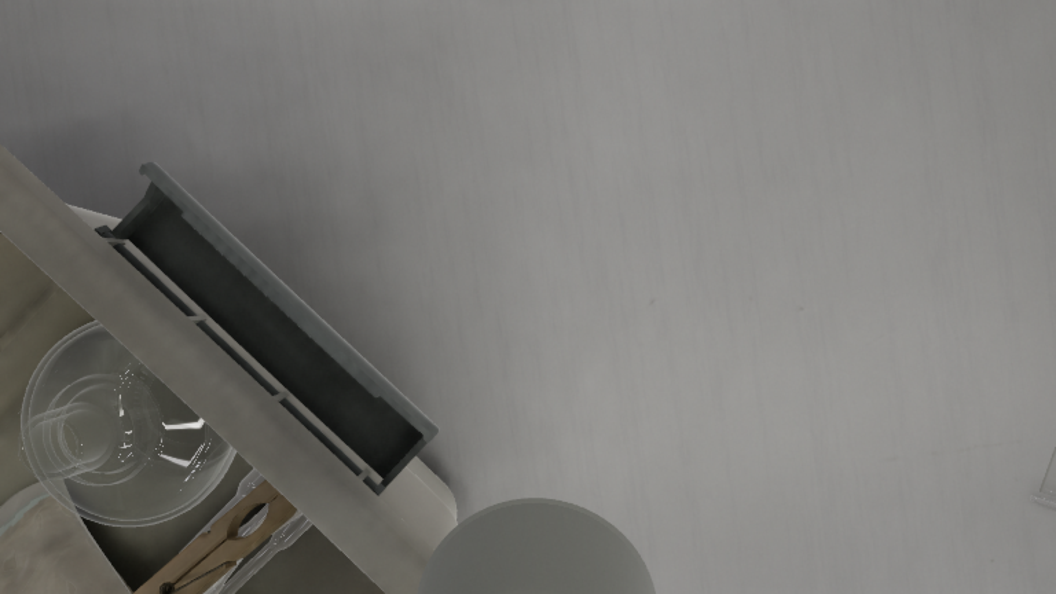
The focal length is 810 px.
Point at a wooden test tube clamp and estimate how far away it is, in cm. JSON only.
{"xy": [209, 565], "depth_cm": 30.7}
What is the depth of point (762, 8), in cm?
33.2
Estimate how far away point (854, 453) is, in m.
0.334
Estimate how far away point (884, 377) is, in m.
0.333
